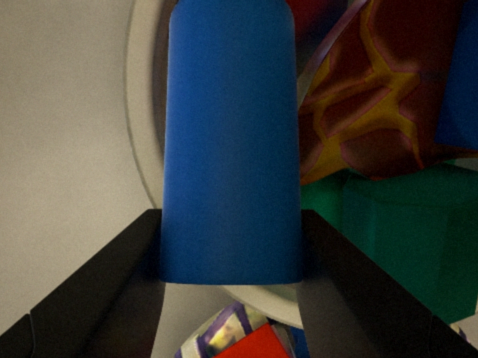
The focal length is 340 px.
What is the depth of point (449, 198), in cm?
8.6
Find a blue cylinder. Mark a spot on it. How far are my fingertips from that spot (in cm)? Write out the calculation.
Where the fingertips would meet: pixel (223, 227), depth: about 8.0 cm
Blue cylinder: pixel (210, 203), depth: about 5.9 cm
Ahead = object depth - fingertip depth = 5.9 - 8.0 = -2.1 cm
Right of the fingertips: about -0.2 cm
Down from the fingertips: about -0.6 cm
Distance = sqrt(ahead^2 + right^2 + down^2) = sqrt((-2.1)^2 + (-0.2)^2 + (-0.6)^2) = 2.2 cm
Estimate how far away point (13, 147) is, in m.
0.155
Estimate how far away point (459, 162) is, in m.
0.142
